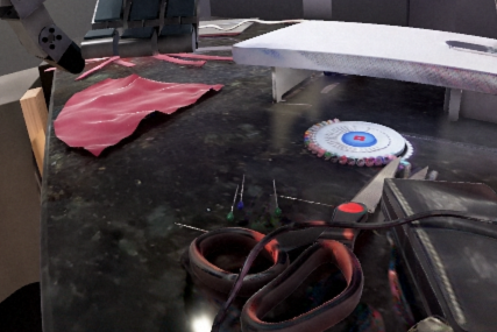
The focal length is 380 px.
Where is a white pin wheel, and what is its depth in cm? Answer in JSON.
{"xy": [325, 138], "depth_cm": 29.2}
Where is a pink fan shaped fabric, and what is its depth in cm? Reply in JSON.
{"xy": [100, 128], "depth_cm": 34.4}
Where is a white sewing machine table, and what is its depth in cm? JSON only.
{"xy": [307, 51], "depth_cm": 30.2}
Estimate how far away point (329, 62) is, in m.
0.30
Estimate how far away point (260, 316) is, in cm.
13.3
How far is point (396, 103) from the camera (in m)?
0.38
